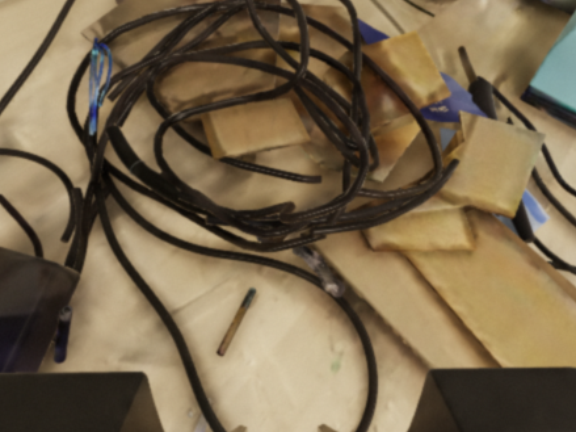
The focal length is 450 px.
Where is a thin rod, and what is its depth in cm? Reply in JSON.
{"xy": [231, 334], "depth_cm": 27.3}
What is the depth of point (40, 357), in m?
0.240
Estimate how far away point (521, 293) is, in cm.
27.7
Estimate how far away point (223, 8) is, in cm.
37.0
